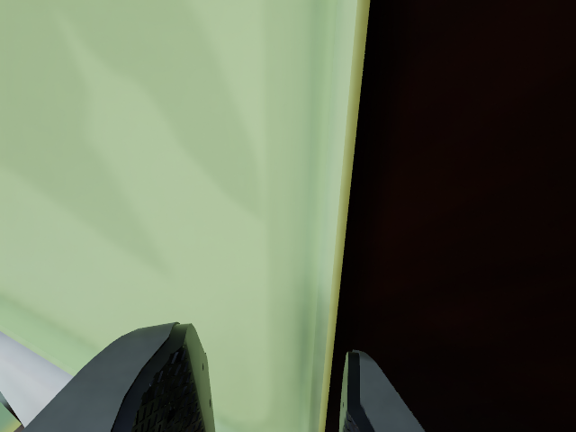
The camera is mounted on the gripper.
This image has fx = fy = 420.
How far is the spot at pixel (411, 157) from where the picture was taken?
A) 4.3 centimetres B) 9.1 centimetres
B)
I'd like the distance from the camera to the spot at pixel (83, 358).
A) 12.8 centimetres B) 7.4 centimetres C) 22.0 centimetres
C)
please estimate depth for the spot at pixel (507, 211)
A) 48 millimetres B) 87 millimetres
B)
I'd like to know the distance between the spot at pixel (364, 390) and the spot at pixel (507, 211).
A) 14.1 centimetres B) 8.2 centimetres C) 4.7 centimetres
C)
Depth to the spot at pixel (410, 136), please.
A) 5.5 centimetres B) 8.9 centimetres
B)
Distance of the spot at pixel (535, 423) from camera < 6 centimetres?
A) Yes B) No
B)
